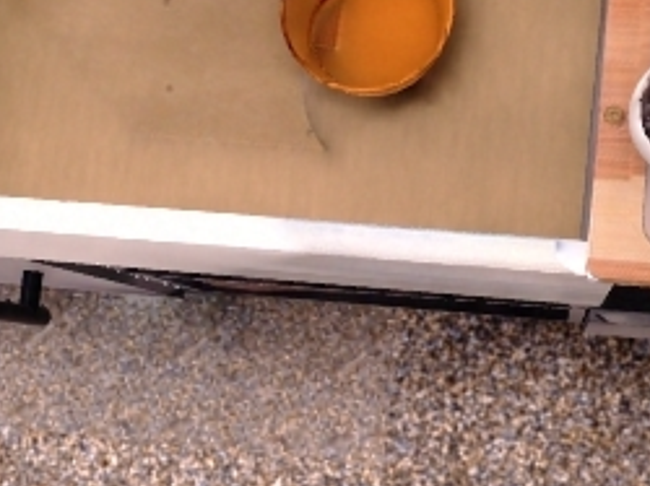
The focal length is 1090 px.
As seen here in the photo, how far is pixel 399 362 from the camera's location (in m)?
0.935

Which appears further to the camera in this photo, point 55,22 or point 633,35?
point 55,22

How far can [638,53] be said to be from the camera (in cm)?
40.1

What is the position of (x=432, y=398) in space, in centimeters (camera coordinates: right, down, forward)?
(9.3, 13.4, 92.5)

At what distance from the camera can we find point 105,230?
1.475 ft

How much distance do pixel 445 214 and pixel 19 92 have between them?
0.223 meters

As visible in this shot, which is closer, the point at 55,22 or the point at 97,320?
the point at 55,22

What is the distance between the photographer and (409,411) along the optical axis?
0.928 metres

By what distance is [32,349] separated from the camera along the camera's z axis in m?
1.005

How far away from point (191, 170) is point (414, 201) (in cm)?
10.9

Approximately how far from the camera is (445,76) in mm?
511

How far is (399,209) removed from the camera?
0.506 metres

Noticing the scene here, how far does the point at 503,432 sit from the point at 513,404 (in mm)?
26

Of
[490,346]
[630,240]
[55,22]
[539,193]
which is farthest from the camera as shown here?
[490,346]

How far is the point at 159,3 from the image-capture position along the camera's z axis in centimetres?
55.1

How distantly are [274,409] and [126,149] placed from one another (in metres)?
0.459

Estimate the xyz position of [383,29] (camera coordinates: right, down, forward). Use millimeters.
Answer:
(28, -101, 518)
